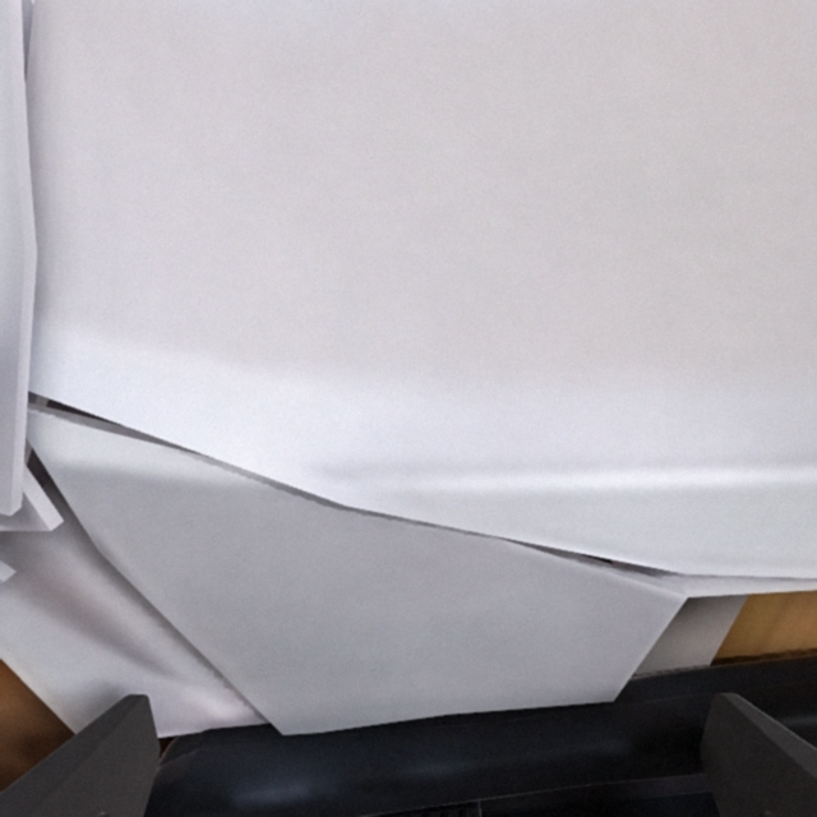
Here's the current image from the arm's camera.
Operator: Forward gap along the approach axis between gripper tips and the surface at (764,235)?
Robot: Roughly 1 cm ahead of the tips.
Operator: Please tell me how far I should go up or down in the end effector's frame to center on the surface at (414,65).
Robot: It's 9 cm up in the gripper's frame.
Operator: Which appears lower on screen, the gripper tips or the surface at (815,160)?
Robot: The gripper tips are lower in the frame.
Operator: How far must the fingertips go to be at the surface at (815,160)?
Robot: Something like 10 cm.
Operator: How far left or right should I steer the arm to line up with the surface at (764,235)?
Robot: Around 4 cm right.
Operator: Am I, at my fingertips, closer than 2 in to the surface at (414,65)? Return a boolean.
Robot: false
